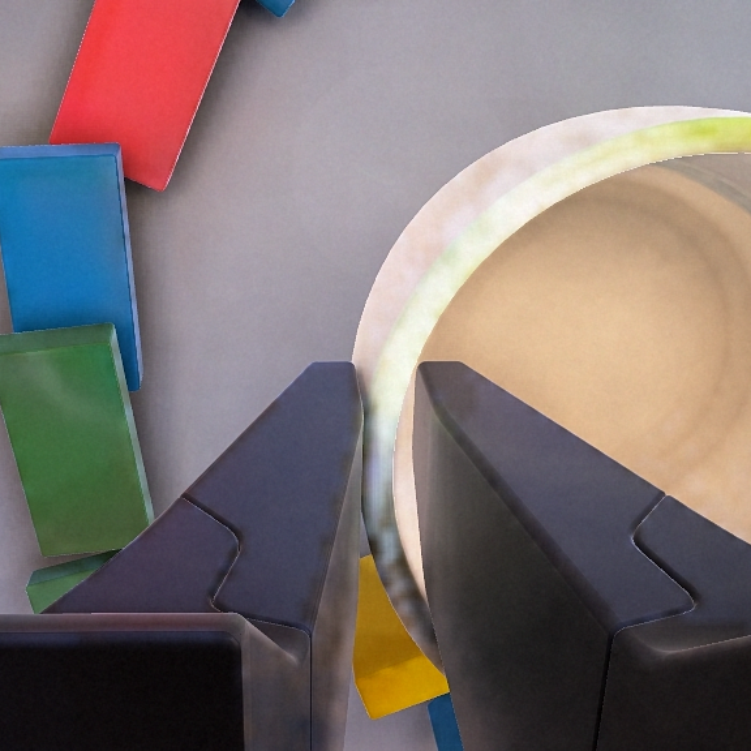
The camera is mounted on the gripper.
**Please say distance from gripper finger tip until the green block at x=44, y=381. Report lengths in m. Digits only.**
0.103

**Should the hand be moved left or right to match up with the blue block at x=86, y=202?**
left

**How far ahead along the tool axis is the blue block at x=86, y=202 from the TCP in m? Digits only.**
0.090

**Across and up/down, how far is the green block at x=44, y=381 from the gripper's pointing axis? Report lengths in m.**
left by 0.050, down by 0.039

